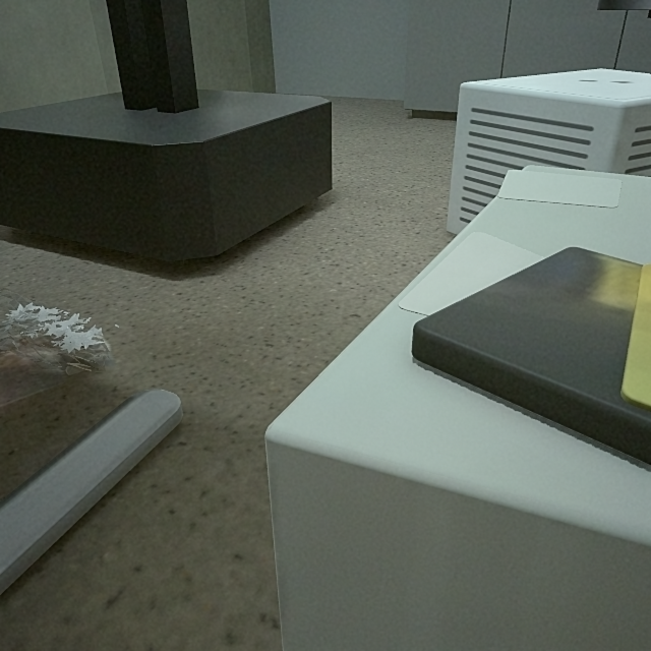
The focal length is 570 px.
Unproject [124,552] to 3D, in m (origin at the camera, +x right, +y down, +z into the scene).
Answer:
(-0.190, 0.215, 0.543)

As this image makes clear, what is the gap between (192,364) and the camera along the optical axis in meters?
0.824

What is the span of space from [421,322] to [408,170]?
1604 millimetres

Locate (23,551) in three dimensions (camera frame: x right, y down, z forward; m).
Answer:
(-0.266, 0.200, 0.506)

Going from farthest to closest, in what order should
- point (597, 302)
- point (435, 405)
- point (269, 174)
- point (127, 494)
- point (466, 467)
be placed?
point (269, 174) > point (127, 494) > point (597, 302) > point (435, 405) > point (466, 467)

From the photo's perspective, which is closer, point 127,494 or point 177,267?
point 127,494

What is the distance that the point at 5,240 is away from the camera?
1272 mm

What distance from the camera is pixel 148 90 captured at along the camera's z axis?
126.0 cm

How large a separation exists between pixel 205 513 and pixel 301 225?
0.865 meters

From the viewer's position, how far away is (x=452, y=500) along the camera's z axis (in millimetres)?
185

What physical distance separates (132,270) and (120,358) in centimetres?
33.0

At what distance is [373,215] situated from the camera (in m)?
1.391

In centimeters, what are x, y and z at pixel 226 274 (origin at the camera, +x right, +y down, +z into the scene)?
(-19.0, -9.9, 109.9)

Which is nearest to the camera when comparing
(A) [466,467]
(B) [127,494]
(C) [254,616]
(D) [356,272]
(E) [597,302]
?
(A) [466,467]

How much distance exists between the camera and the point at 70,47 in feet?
6.789

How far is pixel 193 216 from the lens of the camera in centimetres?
102.6

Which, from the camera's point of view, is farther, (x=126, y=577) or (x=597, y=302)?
(x=126, y=577)

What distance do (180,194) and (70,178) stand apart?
0.240 meters

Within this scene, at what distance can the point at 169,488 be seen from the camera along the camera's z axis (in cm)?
61.4

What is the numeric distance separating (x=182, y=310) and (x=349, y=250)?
391 mm

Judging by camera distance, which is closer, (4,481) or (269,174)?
(4,481)

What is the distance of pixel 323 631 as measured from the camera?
249mm

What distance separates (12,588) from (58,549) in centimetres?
4.8
